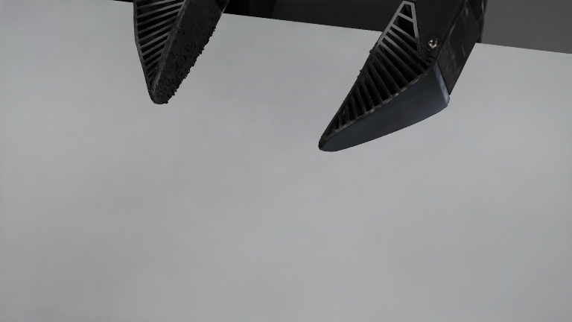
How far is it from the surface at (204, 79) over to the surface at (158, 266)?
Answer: about 13.6 centimetres
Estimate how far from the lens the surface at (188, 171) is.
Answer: about 83.1 centimetres
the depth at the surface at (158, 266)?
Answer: about 78.6 centimetres
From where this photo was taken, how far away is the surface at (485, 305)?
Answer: about 77.3 centimetres
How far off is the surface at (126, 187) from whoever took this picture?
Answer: about 82.2 centimetres
